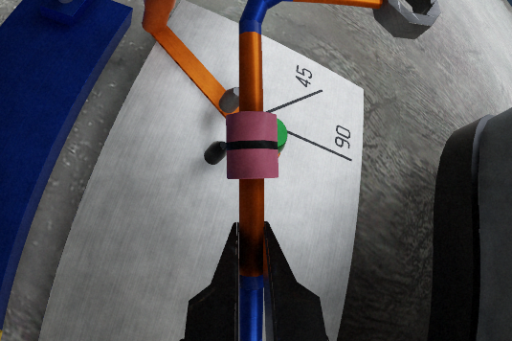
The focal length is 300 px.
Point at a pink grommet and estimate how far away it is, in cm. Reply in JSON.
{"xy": [246, 162], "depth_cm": 8.7}
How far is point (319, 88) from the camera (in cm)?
26.5
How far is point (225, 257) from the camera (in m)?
0.079
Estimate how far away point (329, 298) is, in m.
0.194
